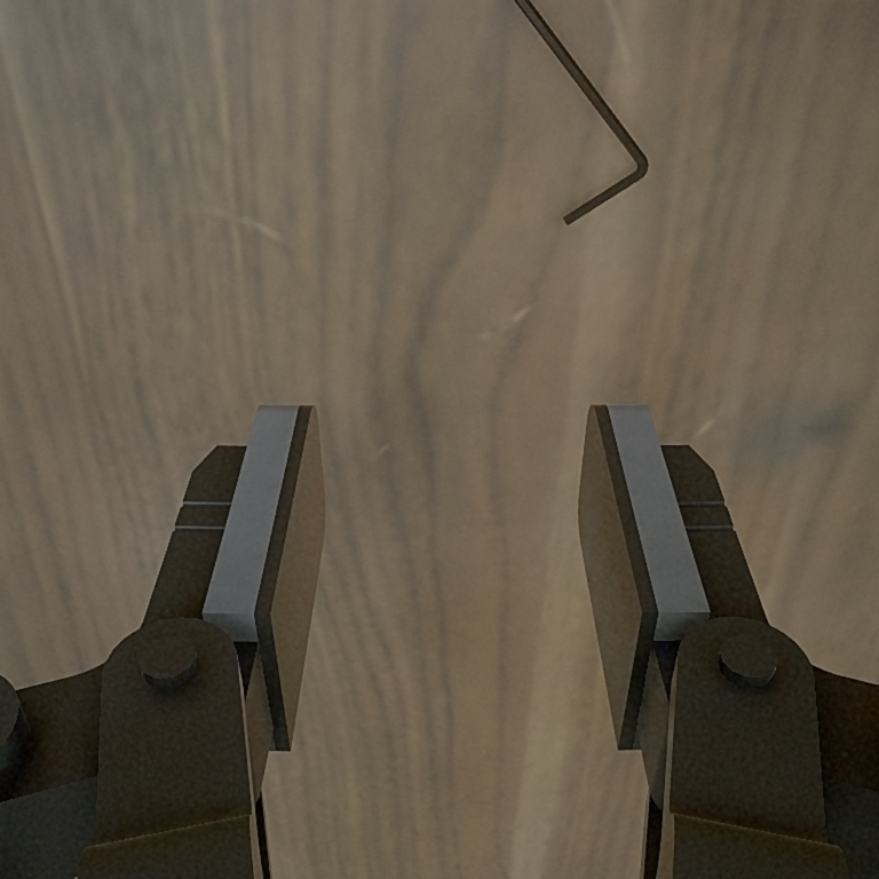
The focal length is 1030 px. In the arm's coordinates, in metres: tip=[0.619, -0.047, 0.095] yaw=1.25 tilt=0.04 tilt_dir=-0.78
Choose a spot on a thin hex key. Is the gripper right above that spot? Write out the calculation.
Thin hex key: at (615, 125)
Going straight down, the gripper lands at: (457, 185)
Gap right in the image ~ 0.028 m
Gap up in the image ~ 0.014 m
Image right, in the arm's axes = (cos(yaw), sin(yaw)) = (cos(1.25), sin(1.25)) = (0.315, 0.949)
Image up, in the arm's axes = (-sin(yaw), cos(yaw)) = (-0.949, 0.315)
Move = gap right * image right + gap up * image up = 0.028 * (0.315, 0.949) + 0.014 * (-0.949, 0.315) = (-0.004, 0.031) m
New position = tip + move = (0.619, -0.047) + (-0.004, 0.031) = (0.615, -0.016) m
Distance to move = sqrt((-0.004)**2 + 0.031**2) = 0.031 m
Lined up (within 0.02 m)? 0.031 >= 0.02, so no
